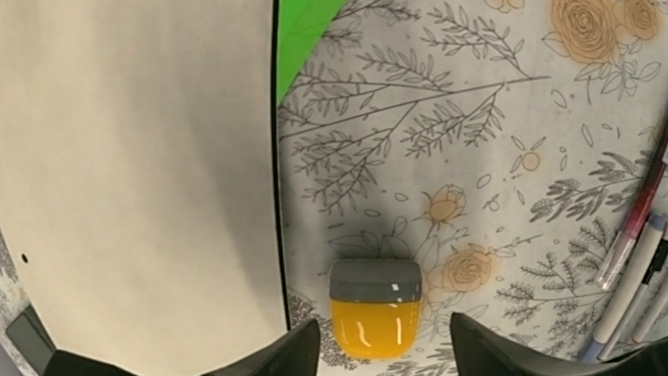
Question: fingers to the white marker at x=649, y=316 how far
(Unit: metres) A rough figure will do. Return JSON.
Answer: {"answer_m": 0.21}

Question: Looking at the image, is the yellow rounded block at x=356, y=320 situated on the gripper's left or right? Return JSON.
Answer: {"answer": "left"}

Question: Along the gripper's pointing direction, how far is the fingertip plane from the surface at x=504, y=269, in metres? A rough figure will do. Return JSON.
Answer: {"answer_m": 0.03}

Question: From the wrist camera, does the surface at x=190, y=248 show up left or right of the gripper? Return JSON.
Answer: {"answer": "left"}

